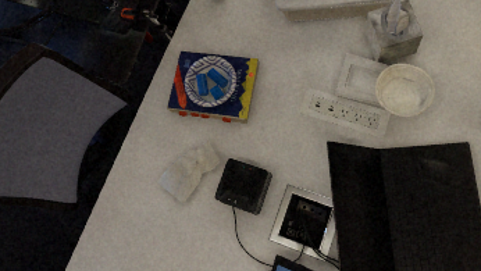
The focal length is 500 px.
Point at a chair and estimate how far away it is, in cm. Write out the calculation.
Pixel: (29, 164)
Endpoints: (10, 205), (76, 62)
Apparent size = sqrt((76 - 10)^2 + (205 - 62)^2) = 157 px
True size: about 44.2 cm
Depth = focal length * true size / apparent size = 500 * 44.2 / 157 = 140.8 cm
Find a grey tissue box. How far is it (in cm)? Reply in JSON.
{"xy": [388, 40], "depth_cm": 129.5}
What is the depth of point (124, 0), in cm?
144.7
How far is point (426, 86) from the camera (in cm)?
132.4
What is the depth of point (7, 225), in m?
2.303
